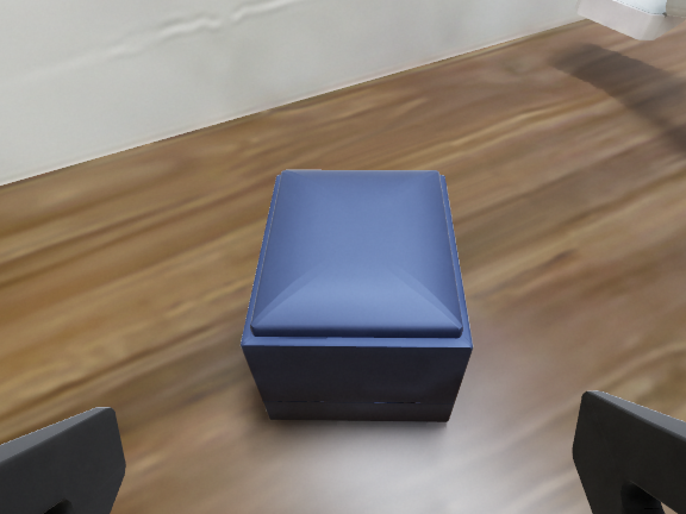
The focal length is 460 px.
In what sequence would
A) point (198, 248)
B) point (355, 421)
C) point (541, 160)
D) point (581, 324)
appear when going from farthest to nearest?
point (541, 160) → point (198, 248) → point (581, 324) → point (355, 421)

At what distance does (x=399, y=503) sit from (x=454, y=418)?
32 mm

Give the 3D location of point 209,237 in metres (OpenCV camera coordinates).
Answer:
(-0.059, -0.009, 0.207)

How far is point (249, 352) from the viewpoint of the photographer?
11.6cm

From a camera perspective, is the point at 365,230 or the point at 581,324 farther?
the point at 581,324

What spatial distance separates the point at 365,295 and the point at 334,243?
0.019 metres

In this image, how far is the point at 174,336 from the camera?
0.174 metres

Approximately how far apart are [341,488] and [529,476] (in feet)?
0.184

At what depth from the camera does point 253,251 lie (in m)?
0.201

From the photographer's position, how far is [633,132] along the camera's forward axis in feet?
0.816

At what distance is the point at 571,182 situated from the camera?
223 millimetres

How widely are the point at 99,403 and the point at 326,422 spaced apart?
77 mm

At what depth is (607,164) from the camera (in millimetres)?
231

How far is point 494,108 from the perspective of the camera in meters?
0.269

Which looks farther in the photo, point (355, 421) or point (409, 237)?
point (355, 421)

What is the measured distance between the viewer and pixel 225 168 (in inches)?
9.45

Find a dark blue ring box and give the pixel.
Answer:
(318, 340)

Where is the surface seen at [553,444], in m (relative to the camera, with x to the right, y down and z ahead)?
(0.065, 0.058, 0.142)
